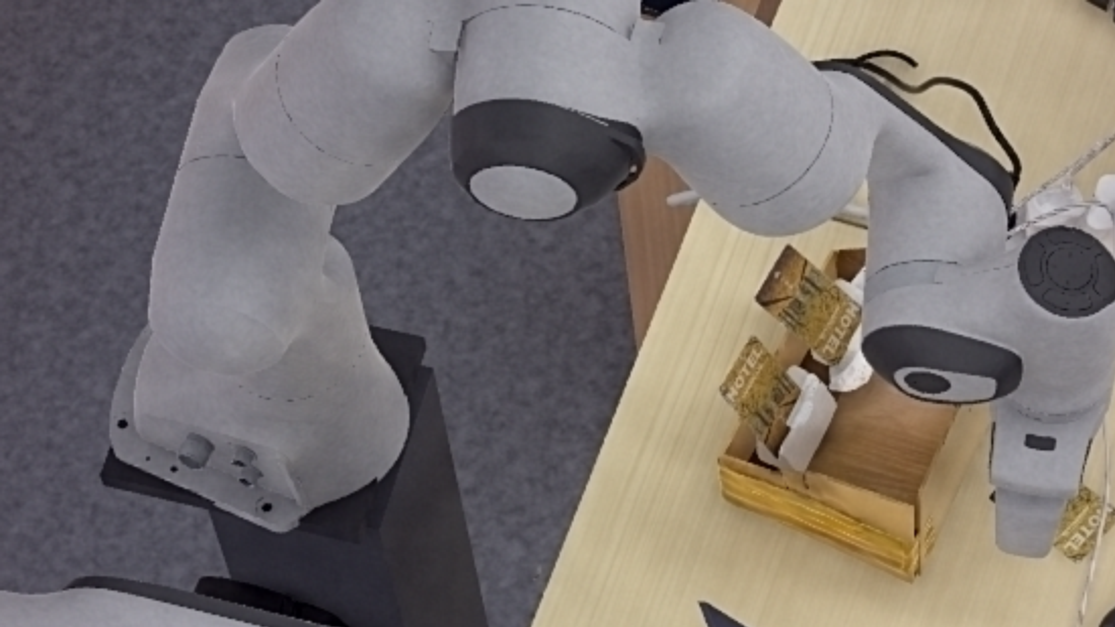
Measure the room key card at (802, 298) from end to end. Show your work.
Physical size ~ 8.4 cm
Edges: (770, 271), (851, 340)
Size in the image = sqrt((851 - 770)**2 + (340 - 271)**2) = 106 px
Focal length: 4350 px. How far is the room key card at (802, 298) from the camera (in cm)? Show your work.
Distance from the camera = focal length * physical size / size in the image = 4350 * 8.4 / 106 = 344.7 cm
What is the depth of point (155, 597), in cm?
252.4
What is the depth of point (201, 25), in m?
4.313
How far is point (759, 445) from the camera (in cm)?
320.9
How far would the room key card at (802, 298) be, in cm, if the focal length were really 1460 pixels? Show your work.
Distance from the camera = focal length * physical size / size in the image = 1460 * 8.4 / 106 = 115.7 cm
